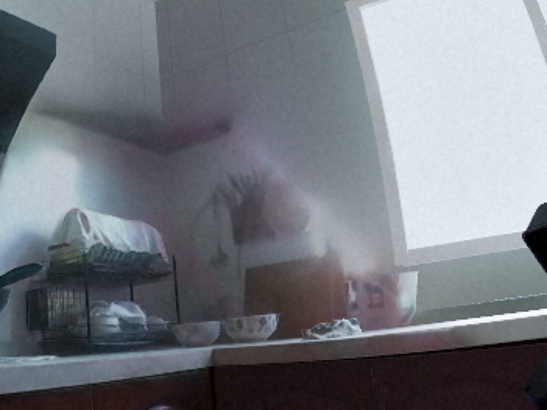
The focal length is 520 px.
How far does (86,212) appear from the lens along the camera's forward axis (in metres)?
1.60

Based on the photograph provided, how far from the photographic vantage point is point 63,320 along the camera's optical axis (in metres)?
1.36

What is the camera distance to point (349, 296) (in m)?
1.55

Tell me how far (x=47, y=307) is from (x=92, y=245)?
23.9 centimetres

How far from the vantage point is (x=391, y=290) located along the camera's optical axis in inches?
58.60

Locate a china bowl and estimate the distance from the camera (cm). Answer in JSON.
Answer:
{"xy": [254, 332], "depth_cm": 152.9}

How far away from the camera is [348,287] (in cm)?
154.9

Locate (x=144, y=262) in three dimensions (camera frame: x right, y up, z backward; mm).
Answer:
(-437, -194, -1696)

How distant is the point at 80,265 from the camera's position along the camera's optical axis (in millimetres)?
1486

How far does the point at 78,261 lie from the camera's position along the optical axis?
145.3cm

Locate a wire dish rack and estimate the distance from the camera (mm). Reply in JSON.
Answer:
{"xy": [88, 247], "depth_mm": 1469}

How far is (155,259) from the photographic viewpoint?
1.79 m

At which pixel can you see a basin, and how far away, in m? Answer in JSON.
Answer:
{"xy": [393, 296], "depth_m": 1.487}

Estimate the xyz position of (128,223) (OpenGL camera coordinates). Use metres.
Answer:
(-0.502, -0.062, -1.739)
